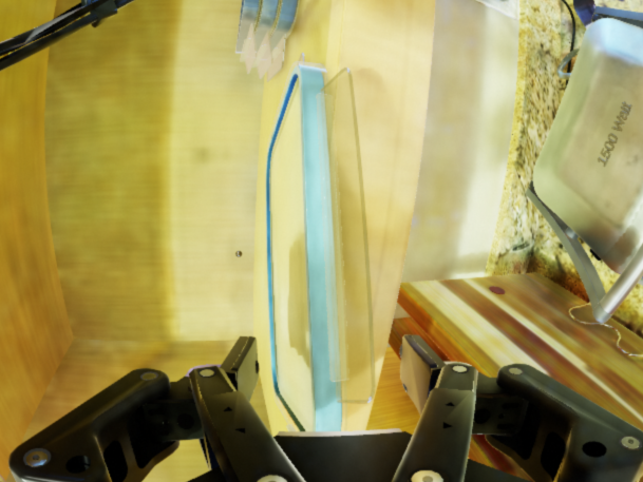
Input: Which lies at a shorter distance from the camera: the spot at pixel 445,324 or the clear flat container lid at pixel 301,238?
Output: clear flat container lid at pixel 301,238
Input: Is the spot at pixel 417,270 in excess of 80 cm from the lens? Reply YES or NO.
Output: NO
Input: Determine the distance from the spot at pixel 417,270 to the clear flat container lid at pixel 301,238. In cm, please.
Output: 43.4
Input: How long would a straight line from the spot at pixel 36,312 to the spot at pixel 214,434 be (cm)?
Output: 40.8
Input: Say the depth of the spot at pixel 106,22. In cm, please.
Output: 29.8
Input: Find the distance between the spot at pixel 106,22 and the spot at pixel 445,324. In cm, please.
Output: 53.5
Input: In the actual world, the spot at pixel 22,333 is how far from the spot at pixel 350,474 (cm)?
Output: 40.3
